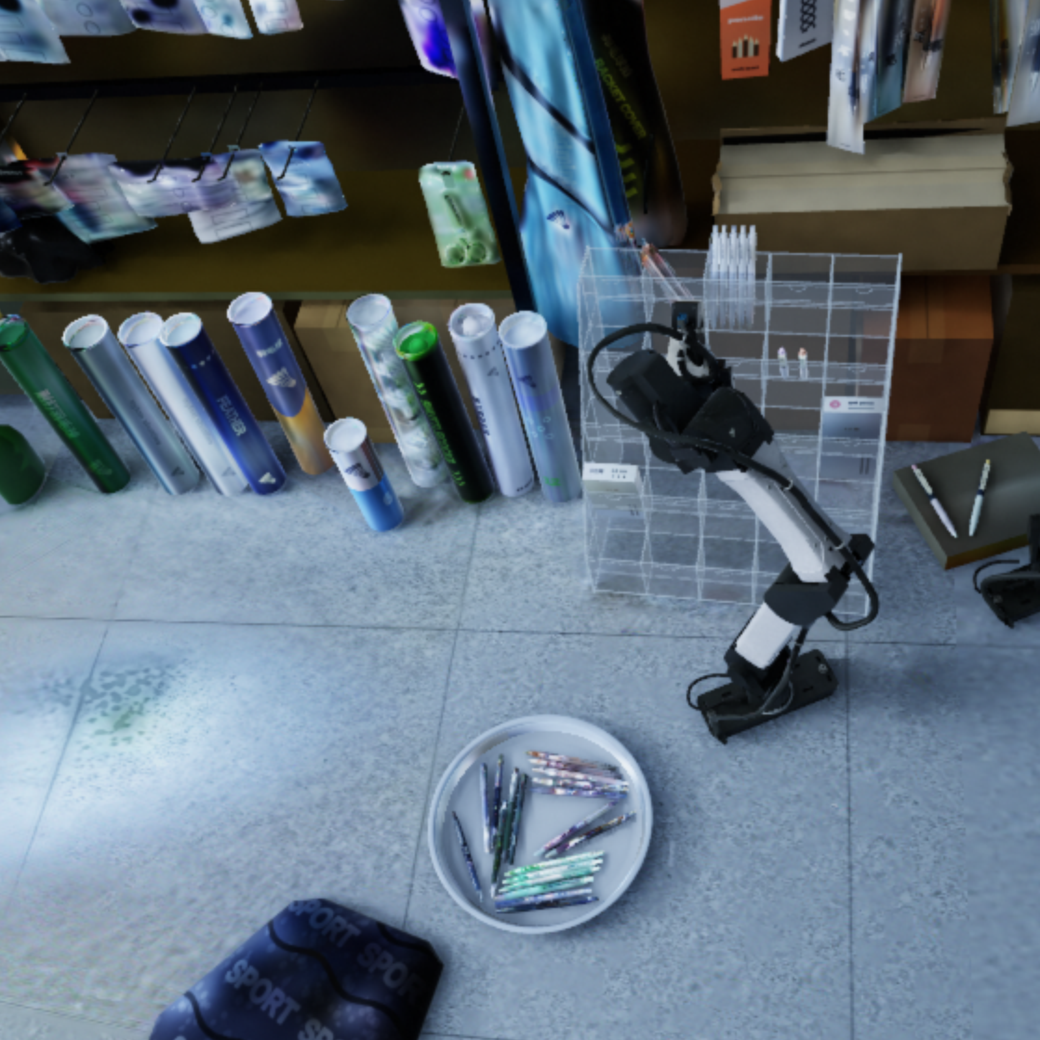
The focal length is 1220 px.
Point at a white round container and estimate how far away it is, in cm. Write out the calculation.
Location: (568, 735)
Endpoints: (427, 824), (653, 824)
Size in the image = 653 − 427 = 226 px
Real size ≈ 32.0 cm
Depth = focal length × real size ÷ size in the image = 1220 × 32.0 ÷ 226 = 172.7 cm
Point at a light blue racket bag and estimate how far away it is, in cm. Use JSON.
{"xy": [549, 41], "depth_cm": 146.3}
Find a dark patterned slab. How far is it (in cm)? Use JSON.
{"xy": [356, 990], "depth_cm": 159.9}
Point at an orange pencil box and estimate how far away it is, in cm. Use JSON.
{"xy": [745, 2], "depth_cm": 145.3}
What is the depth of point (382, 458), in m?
2.165
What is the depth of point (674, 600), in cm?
191.9
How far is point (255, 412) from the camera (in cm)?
223.4
